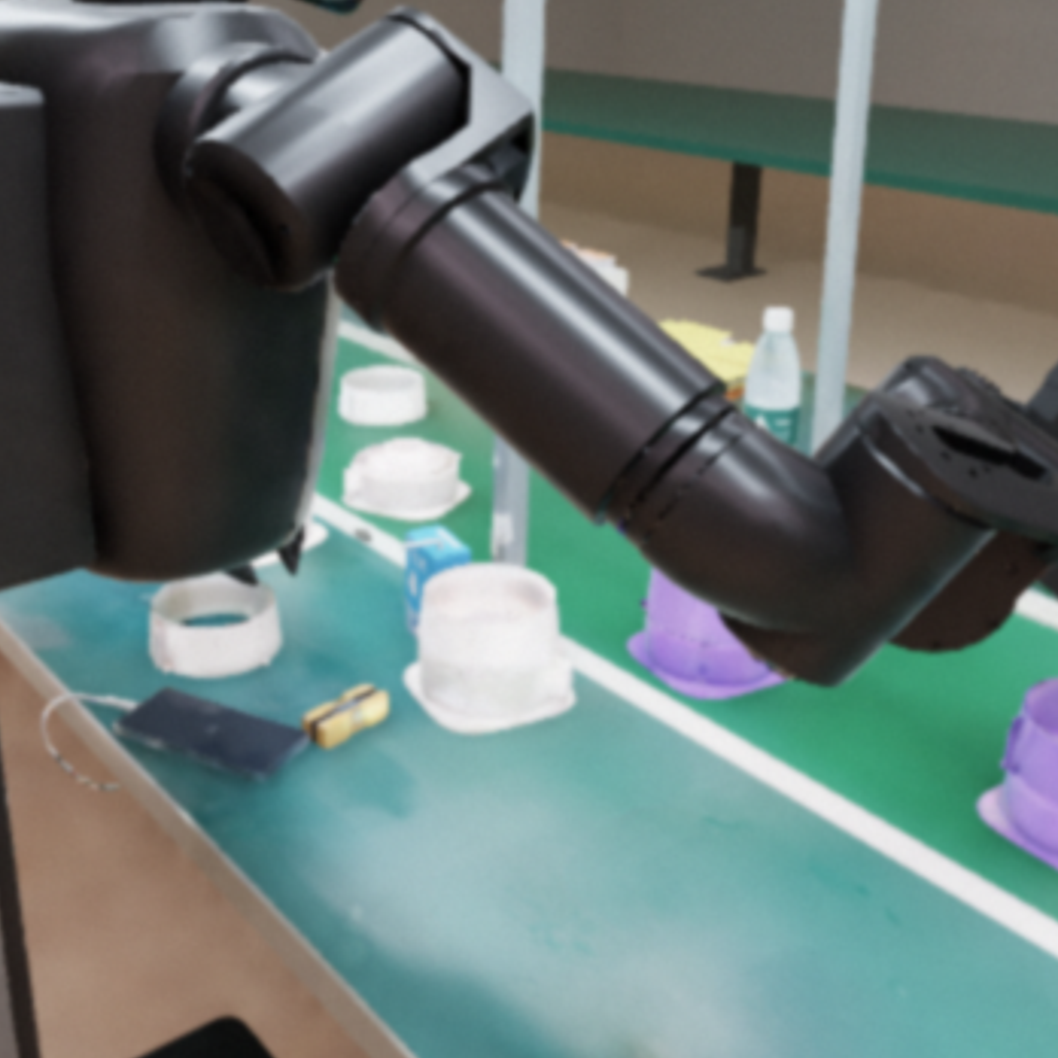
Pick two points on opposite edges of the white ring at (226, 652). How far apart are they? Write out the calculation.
Actual size ≈ 11.9 cm
Edge pixels: (149, 636), (276, 614)
Size in pixels = √((276 - 149)² + (636 - 614)²) = 129 px
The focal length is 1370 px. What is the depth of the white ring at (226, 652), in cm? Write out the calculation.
Distance from the camera = focal length · actual size / size in pixels = 1370 · 11.9 / 129 = 126.4 cm
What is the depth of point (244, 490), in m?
0.814
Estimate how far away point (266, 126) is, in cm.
62.4
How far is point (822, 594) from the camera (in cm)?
56.5
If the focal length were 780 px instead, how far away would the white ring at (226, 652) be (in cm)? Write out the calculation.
Distance from the camera = focal length · actual size / size in pixels = 780 · 11.9 / 129 = 72.0 cm
